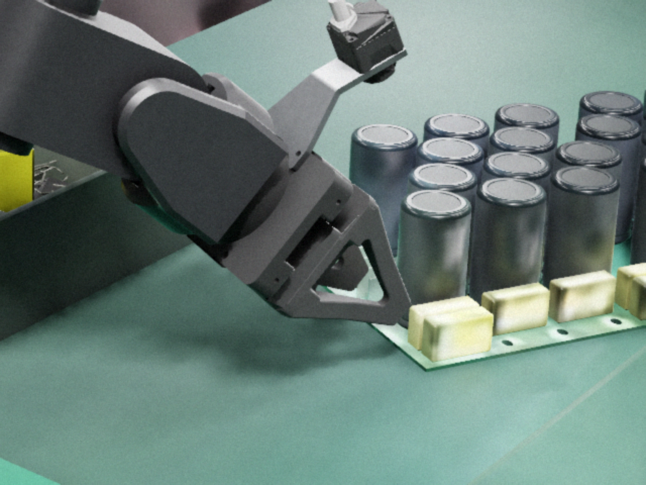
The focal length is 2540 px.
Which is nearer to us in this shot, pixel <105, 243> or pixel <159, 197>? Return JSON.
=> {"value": "pixel <159, 197>"}
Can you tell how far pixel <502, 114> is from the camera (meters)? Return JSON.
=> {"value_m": 1.38}
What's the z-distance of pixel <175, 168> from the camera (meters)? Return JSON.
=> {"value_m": 1.11}
